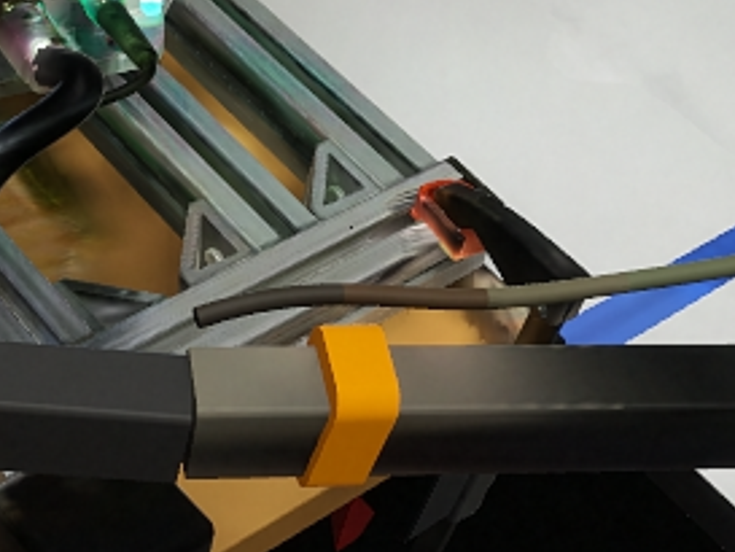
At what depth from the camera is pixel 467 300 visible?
341 mm

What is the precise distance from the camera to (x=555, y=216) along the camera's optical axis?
0.75 metres

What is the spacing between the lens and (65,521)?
512mm

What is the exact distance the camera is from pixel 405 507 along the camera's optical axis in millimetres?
696

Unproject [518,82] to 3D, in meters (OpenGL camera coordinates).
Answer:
(0.078, 0.103, -0.812)

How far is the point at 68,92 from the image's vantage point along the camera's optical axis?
0.59 metres

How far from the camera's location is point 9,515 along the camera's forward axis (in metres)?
0.51

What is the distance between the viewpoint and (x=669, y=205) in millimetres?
771

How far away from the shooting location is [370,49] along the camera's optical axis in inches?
31.63

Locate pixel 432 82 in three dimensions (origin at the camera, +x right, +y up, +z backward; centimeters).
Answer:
(3.2, 10.2, -79.7)

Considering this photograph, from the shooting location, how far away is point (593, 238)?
2.437 ft
